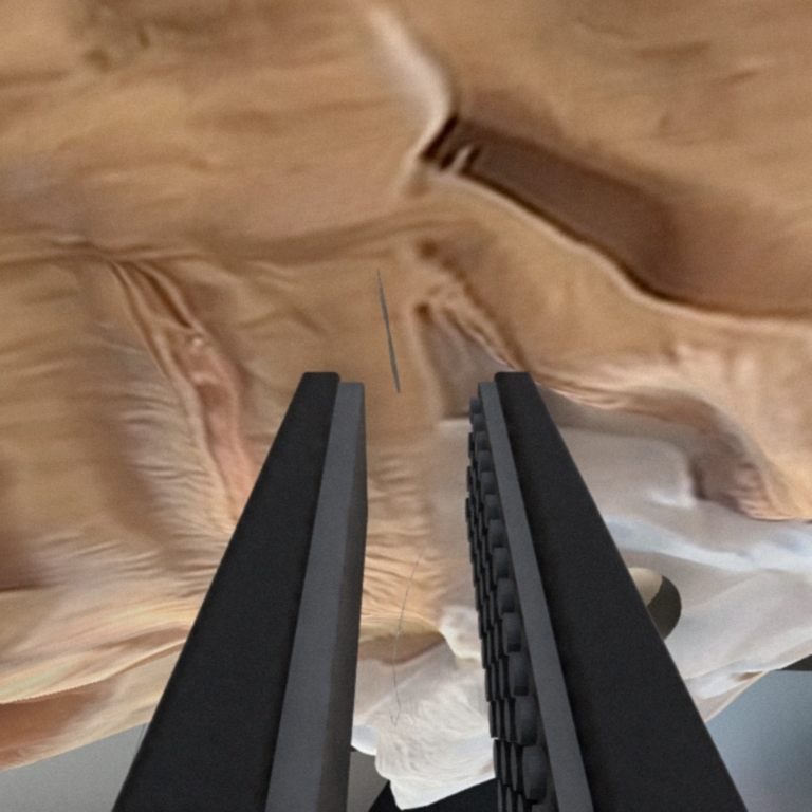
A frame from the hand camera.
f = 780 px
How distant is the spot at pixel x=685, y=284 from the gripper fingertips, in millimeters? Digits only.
42
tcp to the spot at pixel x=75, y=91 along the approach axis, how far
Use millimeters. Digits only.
18
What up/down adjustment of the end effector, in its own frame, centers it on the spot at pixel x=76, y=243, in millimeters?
23 up
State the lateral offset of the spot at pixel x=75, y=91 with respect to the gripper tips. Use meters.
0.041 left
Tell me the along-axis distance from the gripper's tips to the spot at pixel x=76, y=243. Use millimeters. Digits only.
15
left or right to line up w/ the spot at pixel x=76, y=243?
left
